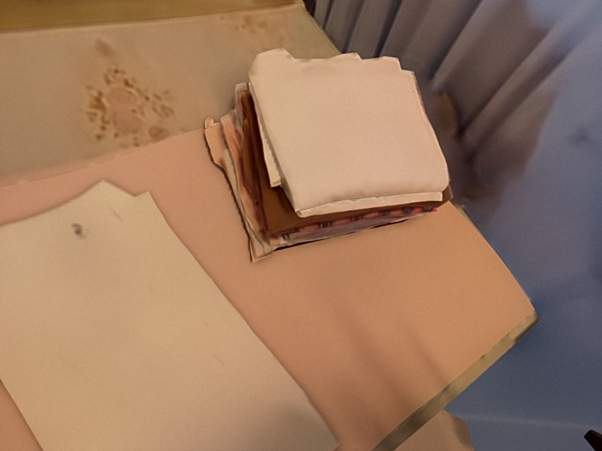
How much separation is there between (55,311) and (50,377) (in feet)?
0.240

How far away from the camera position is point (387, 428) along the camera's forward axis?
448 mm

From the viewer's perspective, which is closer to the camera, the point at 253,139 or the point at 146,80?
the point at 253,139

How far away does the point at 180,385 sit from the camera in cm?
38.9

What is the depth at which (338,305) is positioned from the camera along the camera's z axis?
50.3 cm

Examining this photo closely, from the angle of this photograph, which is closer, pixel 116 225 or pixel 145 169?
pixel 116 225

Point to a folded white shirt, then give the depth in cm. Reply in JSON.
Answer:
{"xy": [391, 151], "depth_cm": 46.0}

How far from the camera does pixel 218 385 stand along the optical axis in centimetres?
40.0

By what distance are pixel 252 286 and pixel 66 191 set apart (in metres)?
0.293

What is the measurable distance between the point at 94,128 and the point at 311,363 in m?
0.486

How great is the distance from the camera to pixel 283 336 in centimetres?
46.1

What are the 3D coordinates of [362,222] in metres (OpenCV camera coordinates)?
(0.097, -0.005, 0.530)

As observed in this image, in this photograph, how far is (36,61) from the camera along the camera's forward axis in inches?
21.83

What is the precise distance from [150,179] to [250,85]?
208 mm

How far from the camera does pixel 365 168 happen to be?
43.9cm

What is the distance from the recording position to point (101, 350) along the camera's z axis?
1.270 ft

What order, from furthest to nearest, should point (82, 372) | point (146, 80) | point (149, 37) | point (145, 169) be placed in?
1. point (149, 37)
2. point (146, 80)
3. point (145, 169)
4. point (82, 372)

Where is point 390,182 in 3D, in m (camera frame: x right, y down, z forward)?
(0.117, -0.057, 0.441)
